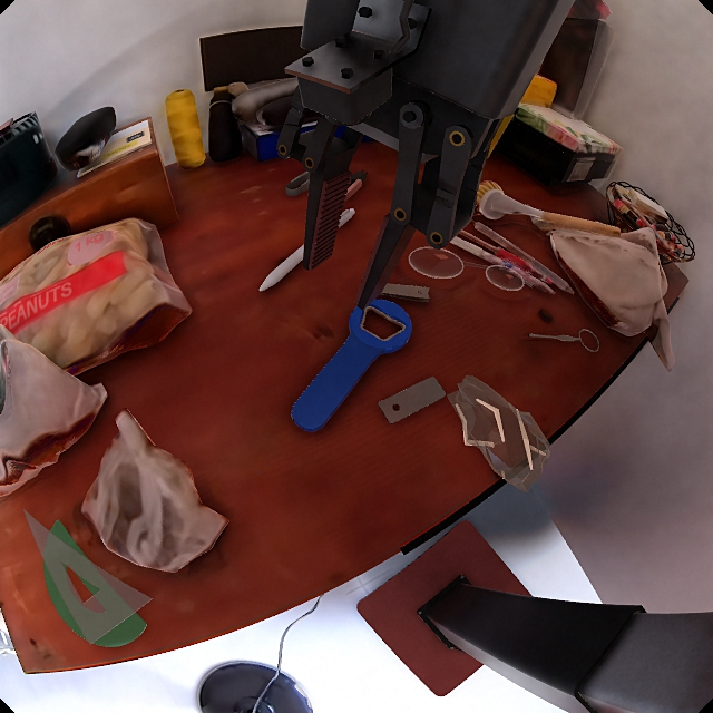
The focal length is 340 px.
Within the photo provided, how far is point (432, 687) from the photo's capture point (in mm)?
690

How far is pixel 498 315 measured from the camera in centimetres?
28.4

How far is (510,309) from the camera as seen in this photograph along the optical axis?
29.0cm

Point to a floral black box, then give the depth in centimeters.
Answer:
(541, 159), 40.8 centimeters

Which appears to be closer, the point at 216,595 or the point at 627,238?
the point at 216,595

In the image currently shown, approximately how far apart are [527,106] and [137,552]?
0.697 metres

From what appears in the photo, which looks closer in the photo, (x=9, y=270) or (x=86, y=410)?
(x=86, y=410)

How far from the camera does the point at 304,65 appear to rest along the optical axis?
78 mm

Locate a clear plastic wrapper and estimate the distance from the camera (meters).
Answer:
[504, 437], 0.208 meters

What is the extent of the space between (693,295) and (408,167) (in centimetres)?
66.8

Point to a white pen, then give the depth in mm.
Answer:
[266, 283], 271 mm

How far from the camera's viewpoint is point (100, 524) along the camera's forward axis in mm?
149

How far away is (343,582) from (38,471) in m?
0.243

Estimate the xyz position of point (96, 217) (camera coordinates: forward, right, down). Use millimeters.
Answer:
(260, -269, -143)

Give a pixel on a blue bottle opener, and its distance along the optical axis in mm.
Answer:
[332,374], 233 mm

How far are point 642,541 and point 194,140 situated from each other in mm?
1374

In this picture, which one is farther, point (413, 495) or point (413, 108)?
point (413, 495)

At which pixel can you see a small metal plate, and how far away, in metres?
[426,394], 0.236 metres

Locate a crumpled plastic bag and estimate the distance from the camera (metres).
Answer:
(130, 520), 0.142 metres

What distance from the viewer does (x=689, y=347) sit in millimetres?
442

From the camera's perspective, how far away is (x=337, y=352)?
0.243 metres

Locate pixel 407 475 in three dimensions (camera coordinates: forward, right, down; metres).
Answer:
(0.208, 0.032, 0.076)

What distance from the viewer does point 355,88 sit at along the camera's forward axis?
7.7 centimetres
